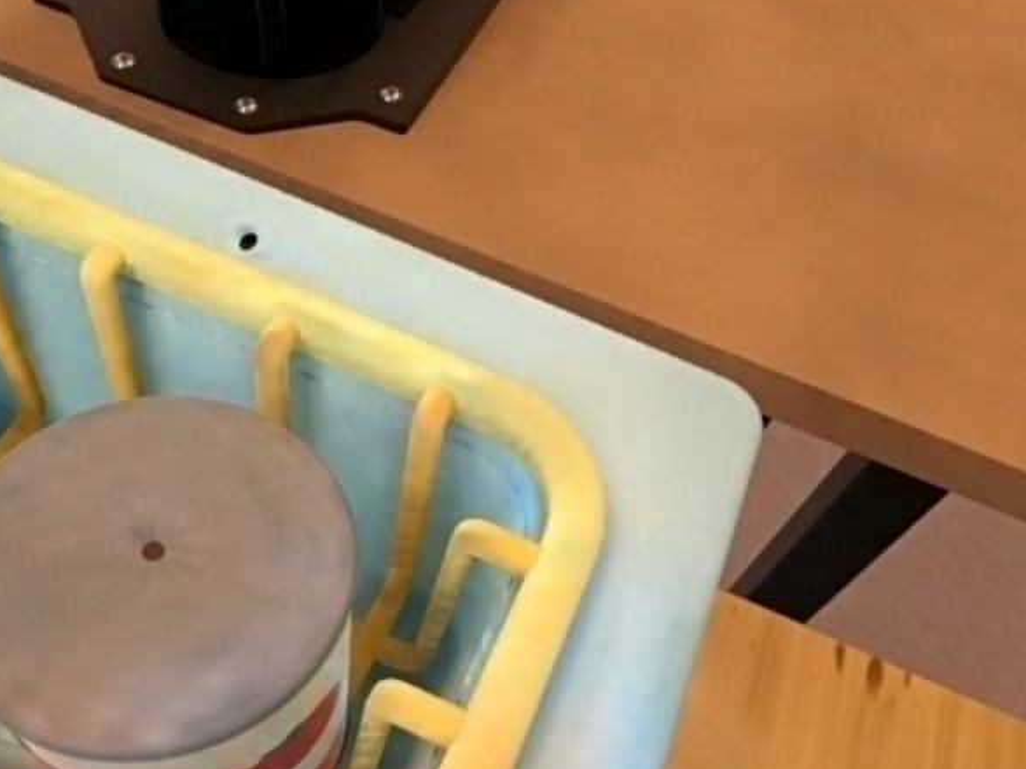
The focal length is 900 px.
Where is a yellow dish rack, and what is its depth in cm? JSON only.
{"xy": [336, 336], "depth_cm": 13.1}
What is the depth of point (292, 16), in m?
0.318
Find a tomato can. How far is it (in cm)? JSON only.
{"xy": [201, 570], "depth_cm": 9.9}
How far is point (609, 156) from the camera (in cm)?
34.3
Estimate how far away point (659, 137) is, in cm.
35.4
